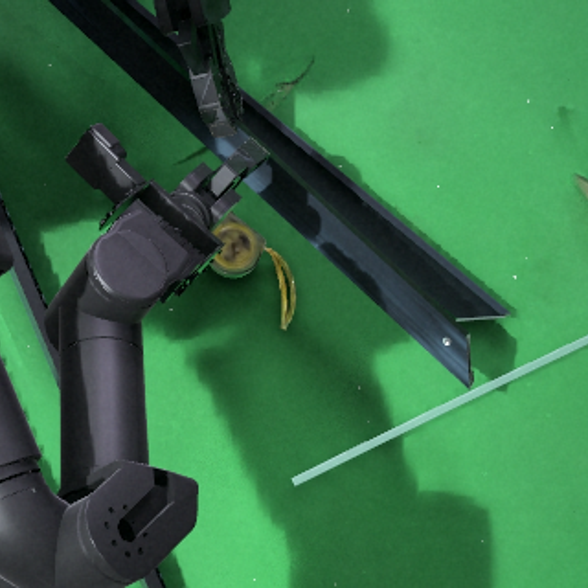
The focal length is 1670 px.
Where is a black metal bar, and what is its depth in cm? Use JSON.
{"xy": [153, 79], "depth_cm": 179.4}
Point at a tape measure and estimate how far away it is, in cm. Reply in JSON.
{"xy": [230, 232], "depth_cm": 182.7}
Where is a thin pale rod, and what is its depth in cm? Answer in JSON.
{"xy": [364, 449], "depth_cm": 181.6}
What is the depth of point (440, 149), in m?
1.918
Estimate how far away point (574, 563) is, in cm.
183.7
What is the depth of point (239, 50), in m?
1.905
